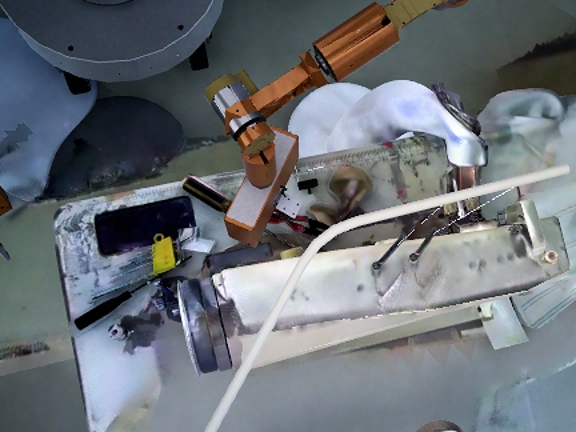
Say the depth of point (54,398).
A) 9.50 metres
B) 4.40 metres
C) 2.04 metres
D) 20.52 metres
C) 2.04 metres

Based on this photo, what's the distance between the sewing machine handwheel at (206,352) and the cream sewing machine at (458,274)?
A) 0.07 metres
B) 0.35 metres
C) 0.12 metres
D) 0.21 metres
B) 0.35 metres

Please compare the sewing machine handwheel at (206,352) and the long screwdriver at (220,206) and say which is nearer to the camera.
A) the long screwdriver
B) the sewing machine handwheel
B) the sewing machine handwheel

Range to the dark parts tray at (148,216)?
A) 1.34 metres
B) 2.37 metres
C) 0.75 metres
A) 1.34 metres

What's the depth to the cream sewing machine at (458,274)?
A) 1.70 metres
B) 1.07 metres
B) 1.07 metres

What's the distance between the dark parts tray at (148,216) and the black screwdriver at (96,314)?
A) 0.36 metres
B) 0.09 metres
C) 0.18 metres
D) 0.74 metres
C) 0.18 metres

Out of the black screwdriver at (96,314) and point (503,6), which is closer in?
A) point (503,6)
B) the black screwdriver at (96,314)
B) the black screwdriver at (96,314)

